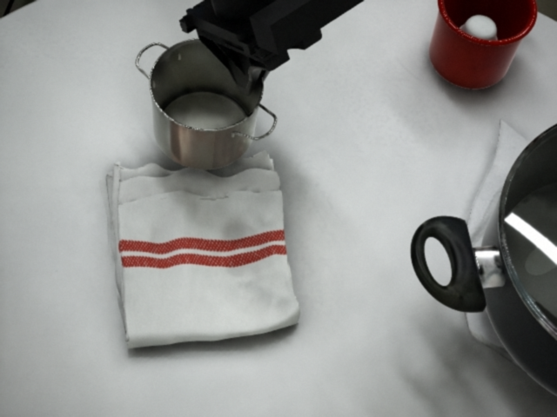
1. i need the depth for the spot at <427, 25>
1174 mm
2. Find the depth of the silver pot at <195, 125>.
1050 mm
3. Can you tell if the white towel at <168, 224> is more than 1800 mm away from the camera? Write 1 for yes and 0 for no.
0
